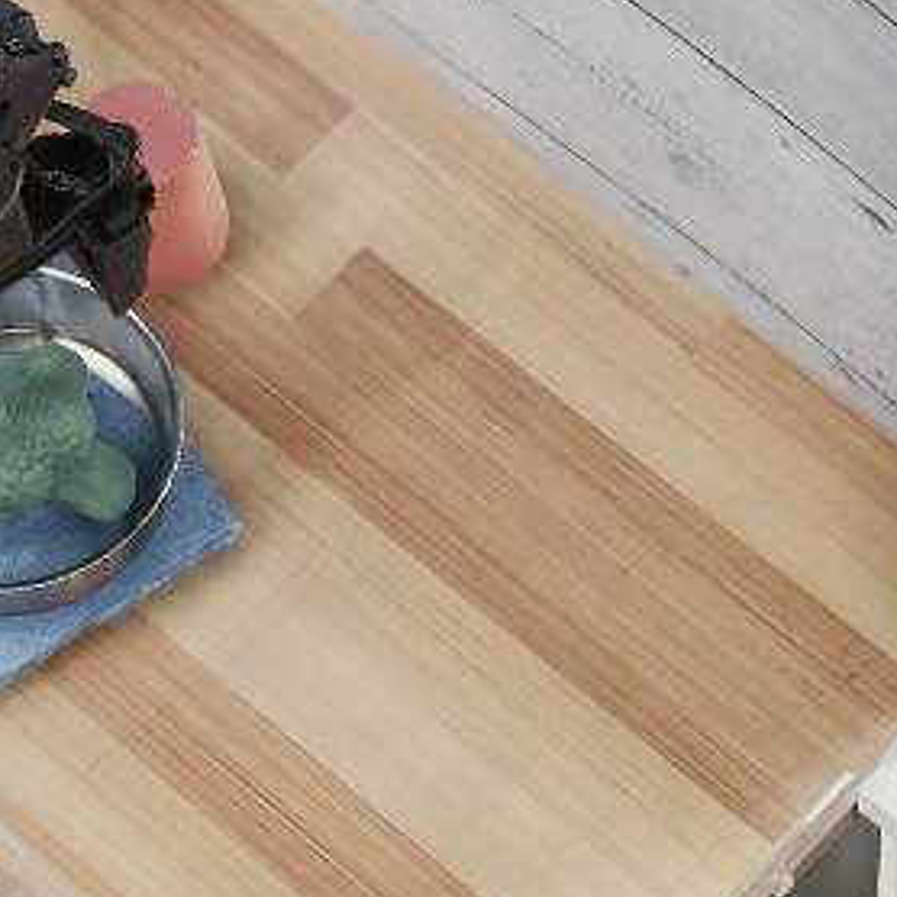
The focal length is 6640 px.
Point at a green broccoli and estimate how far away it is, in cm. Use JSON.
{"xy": [14, 456], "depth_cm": 171.8}
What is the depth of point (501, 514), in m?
1.76
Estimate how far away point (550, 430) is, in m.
1.77
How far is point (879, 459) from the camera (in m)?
1.76
